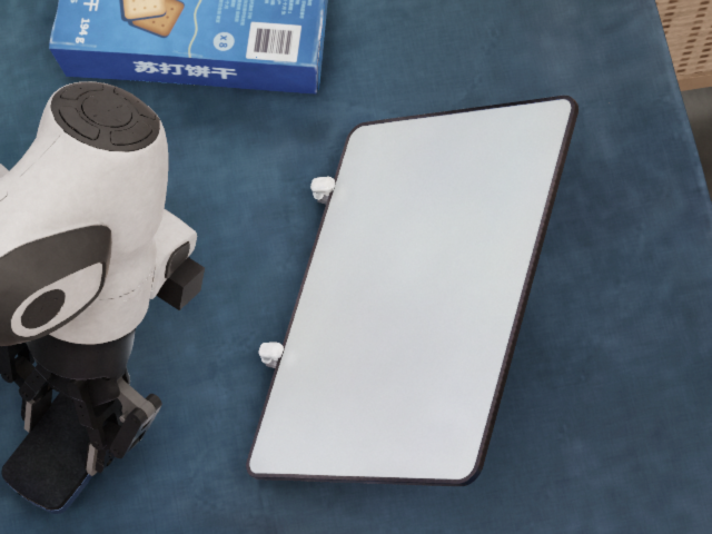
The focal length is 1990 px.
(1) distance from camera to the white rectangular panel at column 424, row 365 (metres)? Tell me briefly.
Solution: Depth: 1.40 meters.
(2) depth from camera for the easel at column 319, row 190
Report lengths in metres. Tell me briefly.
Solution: It's roughly 1.56 meters from the lens.
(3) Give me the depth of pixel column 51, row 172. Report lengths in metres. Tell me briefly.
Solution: Pixel column 51, row 172 sits about 1.20 meters away.
